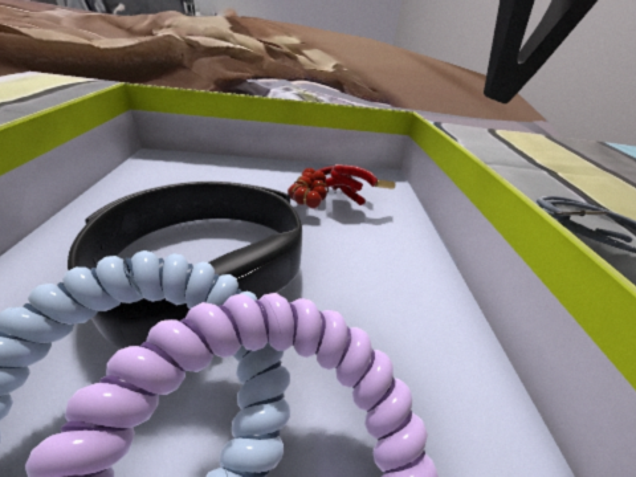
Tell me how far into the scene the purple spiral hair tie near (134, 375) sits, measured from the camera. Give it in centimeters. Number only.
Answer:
3.8
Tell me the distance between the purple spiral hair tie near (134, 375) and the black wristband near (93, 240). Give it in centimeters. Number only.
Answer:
5.8
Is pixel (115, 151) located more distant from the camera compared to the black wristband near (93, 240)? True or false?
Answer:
True.
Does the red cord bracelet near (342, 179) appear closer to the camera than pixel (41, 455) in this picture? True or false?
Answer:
False.
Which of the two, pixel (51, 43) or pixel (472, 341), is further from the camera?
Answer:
pixel (51, 43)
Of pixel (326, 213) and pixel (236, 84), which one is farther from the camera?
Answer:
pixel (236, 84)
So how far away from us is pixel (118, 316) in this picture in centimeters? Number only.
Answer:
5.9
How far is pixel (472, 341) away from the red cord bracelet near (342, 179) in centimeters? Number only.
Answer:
7.4
